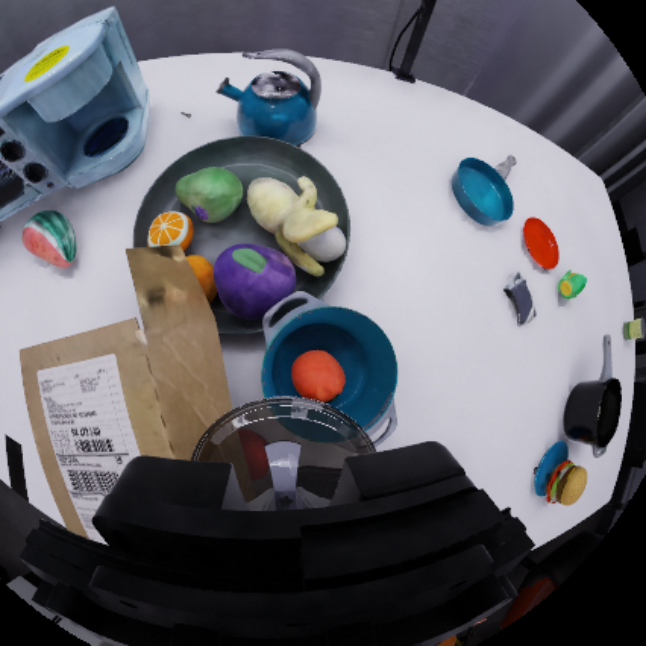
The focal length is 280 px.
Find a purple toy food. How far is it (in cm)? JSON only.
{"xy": [260, 282], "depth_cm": 24.5}
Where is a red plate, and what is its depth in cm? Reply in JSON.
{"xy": [539, 232], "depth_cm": 34.0}
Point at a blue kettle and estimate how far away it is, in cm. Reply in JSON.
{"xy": [290, 116], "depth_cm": 31.7}
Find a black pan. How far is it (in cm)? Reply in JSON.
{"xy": [583, 393], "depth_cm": 23.7}
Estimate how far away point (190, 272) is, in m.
0.248
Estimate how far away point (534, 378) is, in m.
0.284
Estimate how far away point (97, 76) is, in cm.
20.8
